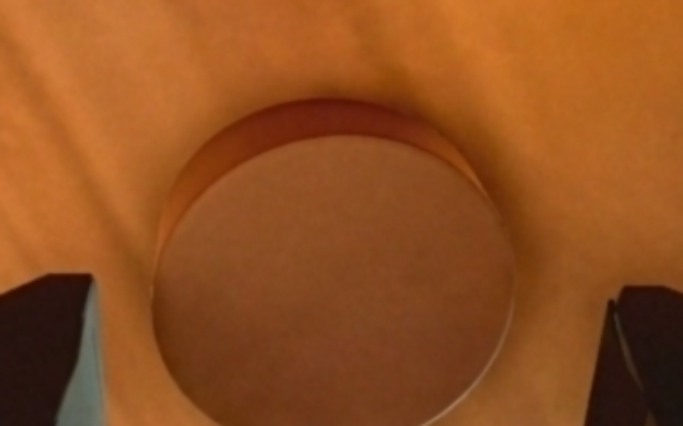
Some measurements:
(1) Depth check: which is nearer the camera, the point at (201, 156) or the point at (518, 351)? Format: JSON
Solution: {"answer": "point at (201, 156)"}
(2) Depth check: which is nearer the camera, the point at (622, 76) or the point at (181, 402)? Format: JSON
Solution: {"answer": "point at (622, 76)"}
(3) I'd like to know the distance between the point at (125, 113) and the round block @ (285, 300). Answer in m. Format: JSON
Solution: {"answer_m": 0.028}
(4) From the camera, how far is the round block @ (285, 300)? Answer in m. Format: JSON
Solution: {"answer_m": 0.119}
